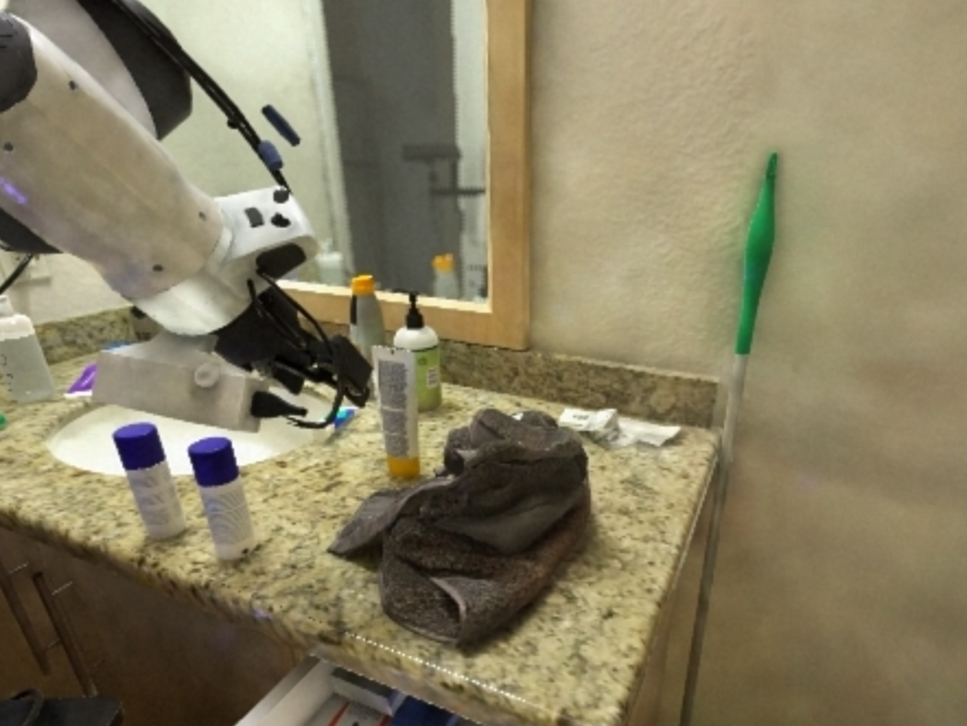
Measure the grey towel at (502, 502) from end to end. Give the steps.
True span ≈ 23.5 cm
Edge pixels: (380, 605), (579, 439)
Span in the image = √((579 − 380)² + (605 − 439)²) = 259 px
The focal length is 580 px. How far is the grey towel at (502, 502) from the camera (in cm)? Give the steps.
Depth = focal length × true span ÷ span in the image = 580 × 23.5 ÷ 259 = 52.6 cm
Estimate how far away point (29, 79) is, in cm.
27.2
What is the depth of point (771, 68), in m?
0.677
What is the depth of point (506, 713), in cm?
42.7
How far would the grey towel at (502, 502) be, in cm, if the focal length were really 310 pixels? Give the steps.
Depth = focal length × true span ÷ span in the image = 310 × 23.5 ÷ 259 = 28.1 cm
